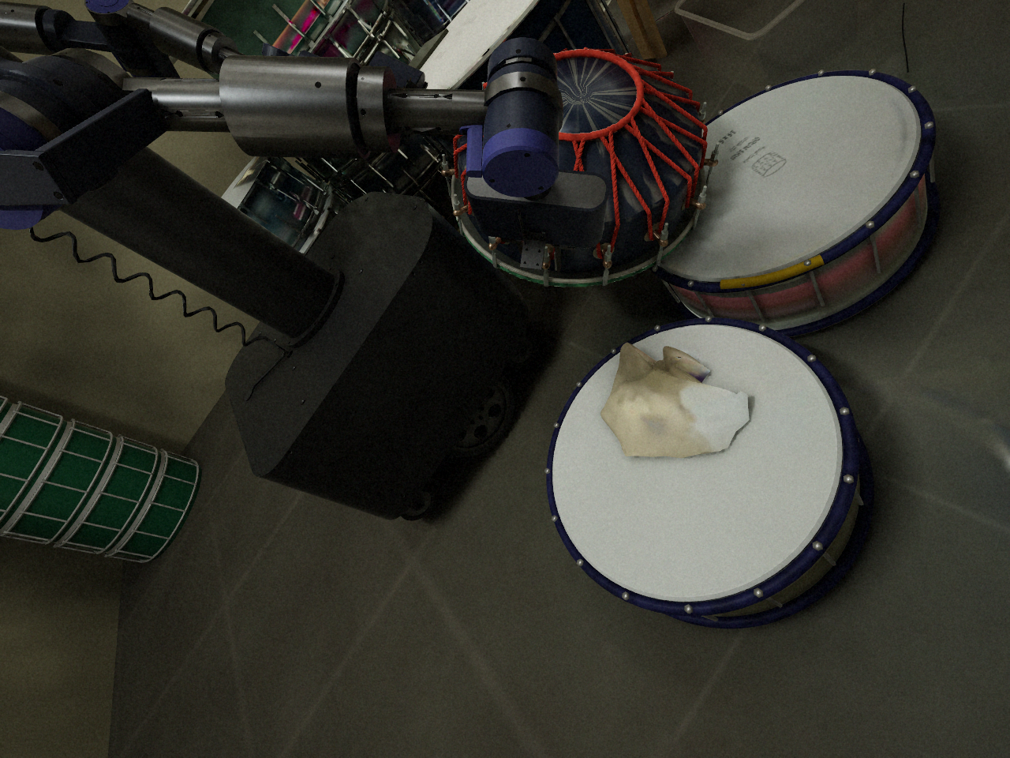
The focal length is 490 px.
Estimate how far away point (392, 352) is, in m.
0.835
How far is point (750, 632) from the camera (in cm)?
63.1
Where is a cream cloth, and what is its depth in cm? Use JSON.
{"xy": [689, 424], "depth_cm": 62.3}
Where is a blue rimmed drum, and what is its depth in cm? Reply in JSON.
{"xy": [663, 522], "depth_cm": 61.2}
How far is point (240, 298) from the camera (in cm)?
88.3
